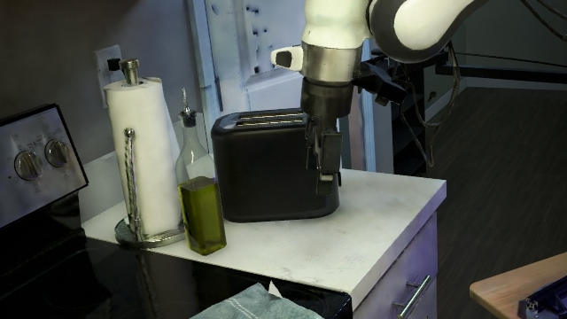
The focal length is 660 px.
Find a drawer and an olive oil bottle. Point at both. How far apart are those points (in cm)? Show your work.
Drawer: at (430, 296), depth: about 144.6 cm
Olive oil bottle: at (189, 173), depth: about 113.4 cm
Difference in the image plane: about 55.6 cm
Depth difference = 144.6 - 113.4 = 31.2 cm
Total distance = sqrt(difference in the image plane^2 + depth difference^2) = sqrt(55.6^2 + 31.2^2) = 63.8 cm
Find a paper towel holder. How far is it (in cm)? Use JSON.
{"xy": [140, 242], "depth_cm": 123.6}
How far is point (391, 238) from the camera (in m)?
1.184
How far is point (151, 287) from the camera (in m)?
1.102
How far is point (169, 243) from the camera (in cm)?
124.3
